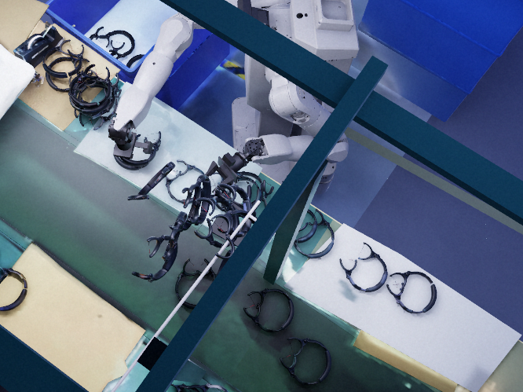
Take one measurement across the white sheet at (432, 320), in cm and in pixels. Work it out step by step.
Physical size ~ 78.7 cm
Endpoints: (319, 257), (502, 360)
Size in pixels = sqrt((502 - 319)**2 + (360 - 257)**2) = 210 px
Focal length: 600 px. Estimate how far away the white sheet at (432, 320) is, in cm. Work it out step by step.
Depth = focal length * physical size / size in pixels = 600 * 78.7 / 210 = 224.9 cm
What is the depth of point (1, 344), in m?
1.021
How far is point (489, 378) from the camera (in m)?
2.260
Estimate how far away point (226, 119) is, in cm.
339.2
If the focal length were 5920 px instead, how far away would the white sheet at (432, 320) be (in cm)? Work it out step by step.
Depth = focal length * physical size / size in pixels = 5920 * 78.7 / 210 = 2218.6 cm
